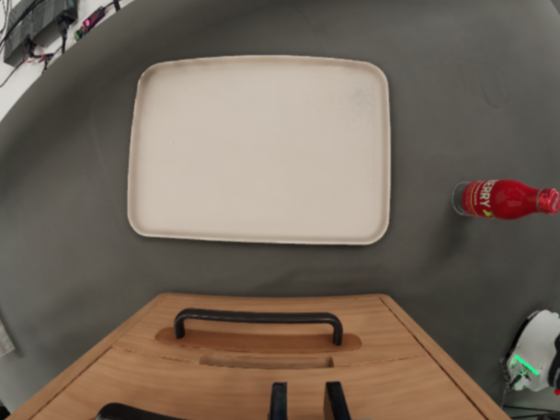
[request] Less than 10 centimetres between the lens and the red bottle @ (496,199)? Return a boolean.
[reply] False
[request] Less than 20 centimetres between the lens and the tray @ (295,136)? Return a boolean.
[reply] False
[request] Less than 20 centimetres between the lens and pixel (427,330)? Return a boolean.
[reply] False
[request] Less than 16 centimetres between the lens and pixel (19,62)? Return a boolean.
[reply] False
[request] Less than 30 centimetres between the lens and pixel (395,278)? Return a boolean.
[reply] False
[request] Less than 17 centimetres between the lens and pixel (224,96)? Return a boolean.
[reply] False
